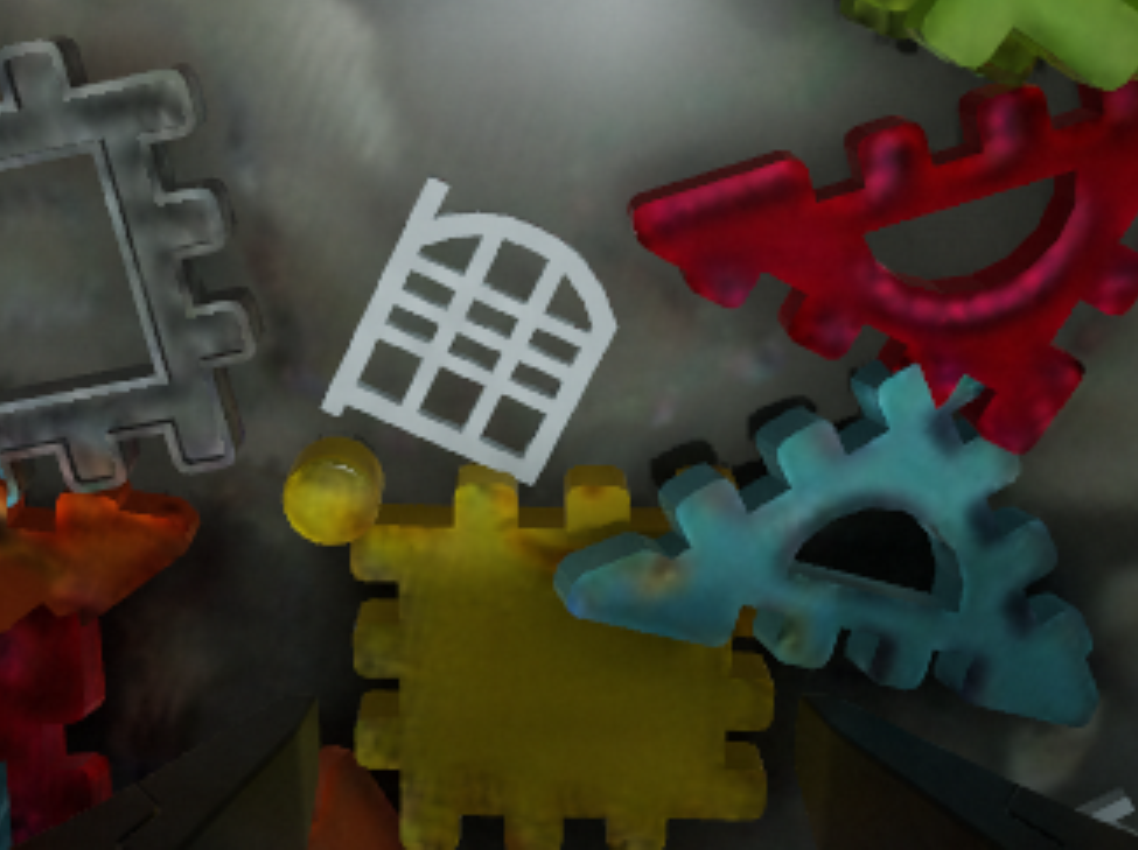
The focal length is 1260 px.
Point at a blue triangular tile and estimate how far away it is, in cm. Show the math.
Position in the image: (947, 487)
Edges: (820, 667), (886, 371)
Size in the image = √((886 − 820)² + (667 − 371)²) = 303 px
Real size ≈ 3.7 cm
Depth = focal length × real size ÷ size in the image = 1260 × 3.7 ÷ 303 = 15.4 cm
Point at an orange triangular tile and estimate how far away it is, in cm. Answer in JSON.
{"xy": [50, 561], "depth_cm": 15.9}
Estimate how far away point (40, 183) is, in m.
0.153
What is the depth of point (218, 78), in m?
0.149
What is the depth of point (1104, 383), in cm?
15.8
